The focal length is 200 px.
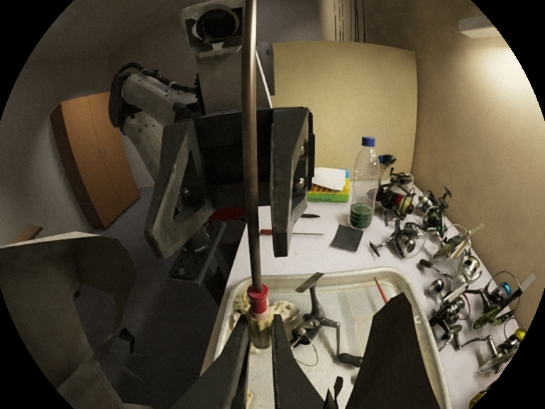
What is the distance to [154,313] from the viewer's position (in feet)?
3.32

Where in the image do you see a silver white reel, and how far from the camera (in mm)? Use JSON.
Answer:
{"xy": [464, 270], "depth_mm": 234}

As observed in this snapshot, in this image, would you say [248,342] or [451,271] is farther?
[451,271]

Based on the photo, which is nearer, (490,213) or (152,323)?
(490,213)

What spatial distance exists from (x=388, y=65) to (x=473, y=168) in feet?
1.37

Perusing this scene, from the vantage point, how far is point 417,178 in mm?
589

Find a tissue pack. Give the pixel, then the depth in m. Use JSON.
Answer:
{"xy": [343, 195], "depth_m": 0.548}

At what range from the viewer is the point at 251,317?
86 millimetres

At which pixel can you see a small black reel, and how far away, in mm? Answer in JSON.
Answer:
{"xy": [450, 311], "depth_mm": 189}

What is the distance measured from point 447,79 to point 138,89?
28.83 inches

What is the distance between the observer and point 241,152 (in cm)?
12.6

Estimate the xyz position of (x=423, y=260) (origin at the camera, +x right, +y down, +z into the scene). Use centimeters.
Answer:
(30.8, 11.5, 30.7)

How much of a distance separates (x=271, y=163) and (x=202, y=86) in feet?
0.27

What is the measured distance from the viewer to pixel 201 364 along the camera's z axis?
2.429 feet

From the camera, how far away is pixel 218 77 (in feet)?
0.34

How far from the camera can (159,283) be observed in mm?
1246

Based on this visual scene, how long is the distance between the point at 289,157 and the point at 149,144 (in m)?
0.35

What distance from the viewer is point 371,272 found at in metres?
0.31

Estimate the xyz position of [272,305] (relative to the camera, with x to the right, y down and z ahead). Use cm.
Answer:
(0.1, 15.9, 28.0)

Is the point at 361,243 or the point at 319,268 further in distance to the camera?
the point at 361,243
